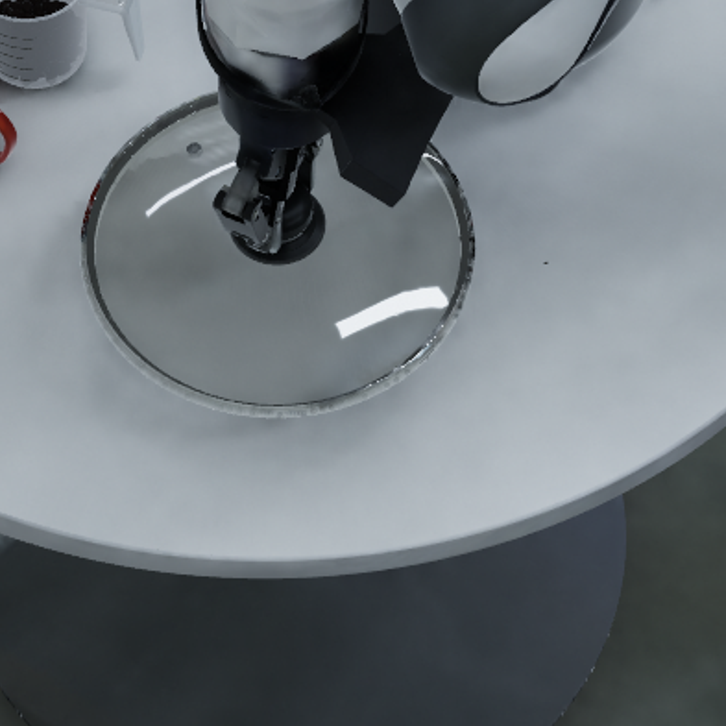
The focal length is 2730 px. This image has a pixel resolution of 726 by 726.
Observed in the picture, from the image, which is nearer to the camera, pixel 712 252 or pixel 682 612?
pixel 712 252

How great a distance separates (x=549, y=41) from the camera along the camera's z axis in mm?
1402

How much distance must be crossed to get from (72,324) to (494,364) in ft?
0.892

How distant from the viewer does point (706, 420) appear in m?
1.735

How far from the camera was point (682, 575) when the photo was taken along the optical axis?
8.245ft

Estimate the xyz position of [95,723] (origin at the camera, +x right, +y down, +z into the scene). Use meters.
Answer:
(-0.236, 0.317, 2.402)

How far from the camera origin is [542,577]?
2.490m

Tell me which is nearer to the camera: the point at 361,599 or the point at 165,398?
the point at 165,398

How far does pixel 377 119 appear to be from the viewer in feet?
4.959

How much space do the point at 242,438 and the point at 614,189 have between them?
0.313 m

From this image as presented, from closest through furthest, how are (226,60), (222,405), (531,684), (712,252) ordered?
(226,60) < (222,405) < (712,252) < (531,684)

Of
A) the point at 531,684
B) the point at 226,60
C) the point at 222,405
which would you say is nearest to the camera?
the point at 226,60

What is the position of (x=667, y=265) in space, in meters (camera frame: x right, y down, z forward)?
(0.200, -0.064, 1.795)

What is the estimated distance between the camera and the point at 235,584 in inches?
96.51

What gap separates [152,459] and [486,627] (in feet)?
2.663

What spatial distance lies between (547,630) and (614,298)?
2.431 ft

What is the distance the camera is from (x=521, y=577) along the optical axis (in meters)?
2.487

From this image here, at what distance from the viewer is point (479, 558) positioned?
98.00 inches

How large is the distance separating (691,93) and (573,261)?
0.164m

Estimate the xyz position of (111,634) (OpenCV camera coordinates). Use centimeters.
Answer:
(-22.5, 24.3, 244.0)

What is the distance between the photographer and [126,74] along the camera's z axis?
1.858 m

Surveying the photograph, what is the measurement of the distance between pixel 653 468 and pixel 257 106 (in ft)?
1.239

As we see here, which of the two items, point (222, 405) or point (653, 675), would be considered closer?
point (222, 405)
